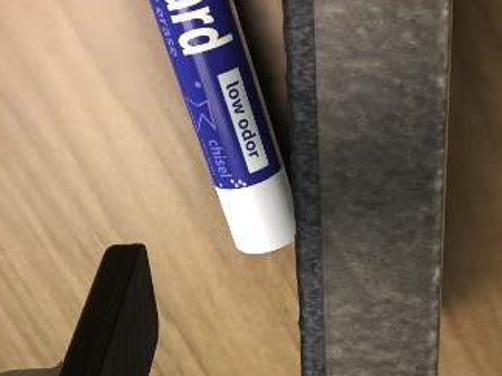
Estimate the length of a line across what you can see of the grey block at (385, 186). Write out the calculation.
Physical size ≈ 3.0 cm
Edge pixels: (291, 186), (446, 186)
Size in pixels = 446 - 291 = 155 px
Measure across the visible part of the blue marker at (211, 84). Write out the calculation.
Physical size ≈ 1.7 cm
Edge pixels: (183, 95), (253, 70)
Size in pixels = √((253 - 183)² + (95 - 70)²) = 74 px
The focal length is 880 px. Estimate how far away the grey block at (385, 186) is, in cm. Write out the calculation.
Distance from the camera = focal length × physical size / size in pixels = 880 × 3.0 / 155 = 17.0 cm
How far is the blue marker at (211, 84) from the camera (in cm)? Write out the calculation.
Distance from the camera = focal length × physical size / size in pixels = 880 × 1.7 / 74 = 20.2 cm
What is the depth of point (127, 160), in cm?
22.3
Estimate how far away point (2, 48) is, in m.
0.210
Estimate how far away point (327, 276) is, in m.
0.179
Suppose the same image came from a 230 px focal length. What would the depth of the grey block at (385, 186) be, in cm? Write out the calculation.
Distance from the camera = focal length × physical size / size in pixels = 230 × 3.0 / 155 = 4.5 cm
